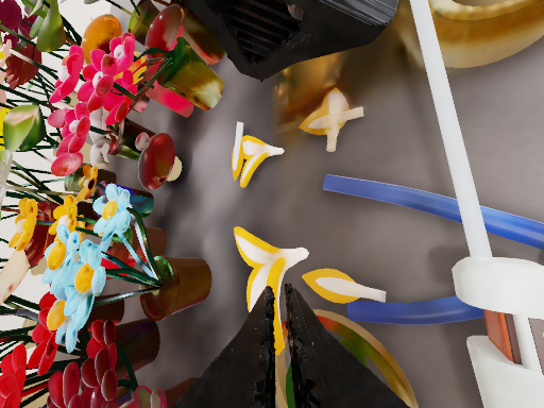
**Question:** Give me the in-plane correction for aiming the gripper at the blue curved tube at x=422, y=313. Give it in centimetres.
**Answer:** 7.9 centimeters to the right and 2.3 centimeters down

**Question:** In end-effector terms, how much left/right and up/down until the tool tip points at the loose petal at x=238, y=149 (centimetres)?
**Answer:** 3.6 centimeters to the left and 5.7 centimeters up

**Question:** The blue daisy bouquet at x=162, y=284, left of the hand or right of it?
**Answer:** left

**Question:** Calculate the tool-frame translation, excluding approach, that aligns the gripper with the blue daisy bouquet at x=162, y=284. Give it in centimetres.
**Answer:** 10.0 centimeters to the left and 5.4 centimeters down

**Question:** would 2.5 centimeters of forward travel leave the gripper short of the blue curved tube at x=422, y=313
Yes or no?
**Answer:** no

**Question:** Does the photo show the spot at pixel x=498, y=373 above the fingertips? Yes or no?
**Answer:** no

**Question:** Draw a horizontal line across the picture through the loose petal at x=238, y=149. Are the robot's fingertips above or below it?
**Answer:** below

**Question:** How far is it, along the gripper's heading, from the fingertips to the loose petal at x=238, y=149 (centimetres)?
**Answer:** approx. 12.6 centimeters

